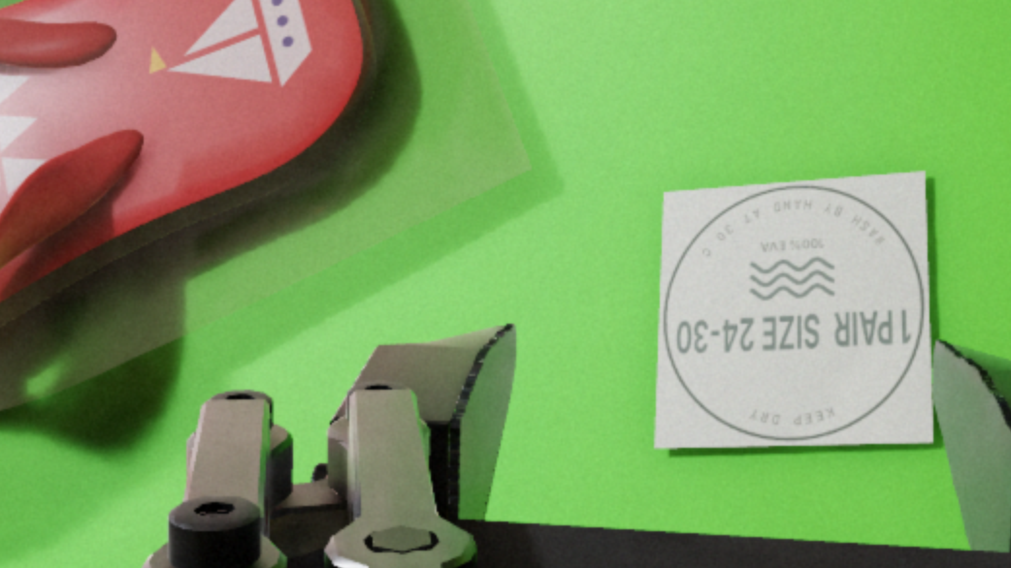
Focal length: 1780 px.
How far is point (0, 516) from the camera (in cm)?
34.5
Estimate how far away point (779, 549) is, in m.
0.146
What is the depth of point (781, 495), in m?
0.313
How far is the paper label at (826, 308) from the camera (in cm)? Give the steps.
Actual size ≈ 4.9 cm
Edges: (659, 312), (929, 307)
Size in the image = √((929 − 659)² + (312 − 307)²) = 270 px
Depth = focal length × actual size ÷ size in the image = 1780 × 4.9 ÷ 270 = 32.3 cm
